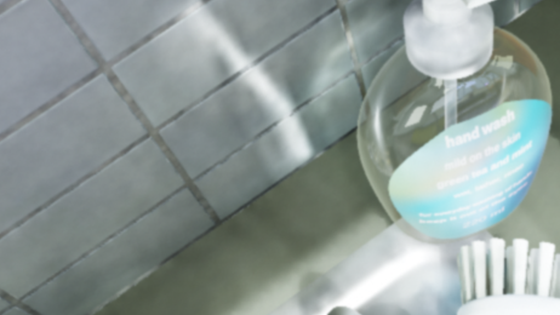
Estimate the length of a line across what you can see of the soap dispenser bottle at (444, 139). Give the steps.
True span: about 7.2 cm
Opposite edges: (360, 157), (551, 117)
Span in pixels = sqrt((551 - 360)^2 + (157 - 117)^2) = 195 px
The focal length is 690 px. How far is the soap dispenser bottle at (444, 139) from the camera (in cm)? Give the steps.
Depth = focal length * true span / span in pixels = 690 * 7.2 / 195 = 25.5 cm
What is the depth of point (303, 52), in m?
0.309
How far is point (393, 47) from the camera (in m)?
0.340
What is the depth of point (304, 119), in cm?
34.3
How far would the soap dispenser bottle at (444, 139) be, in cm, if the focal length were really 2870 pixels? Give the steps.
Depth = focal length * true span / span in pixels = 2870 * 7.2 / 195 = 106.0 cm
